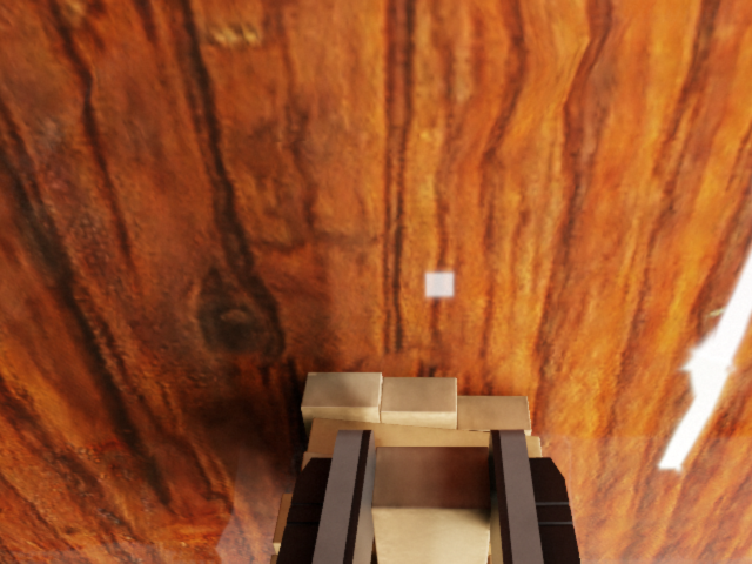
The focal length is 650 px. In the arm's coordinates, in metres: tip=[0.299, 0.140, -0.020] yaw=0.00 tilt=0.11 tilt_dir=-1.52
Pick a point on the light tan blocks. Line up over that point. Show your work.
Light tan blocks: pixel (437, 403)
Where the gripper would land: (434, 263)
Error right in the image ≈ 0.001 m
Error up in the image ≈ -0.050 m
Image right, in the arm's axes = (cos(yaw), sin(yaw)) = (cos(0.00), sin(0.00)) = (1.000, 0.000)
Image up, in the arm's axes = (-sin(yaw), cos(yaw)) = (0.000, 1.000)
Move = error right × image right + error up × image up = 0.001 × (1.000, 0.000) + (-0.050) × (0.000, 1.000) = (0.001, -0.050) m
New position = tip + move = (0.299, 0.140) + (0.001, -0.050) = (0.300, 0.090) m
Distance to move = √(0.001² + (-0.050)²) = 0.050 m
Lined up to begin with (within 0.02 m)? 0.050 ≥ 0.02, so no
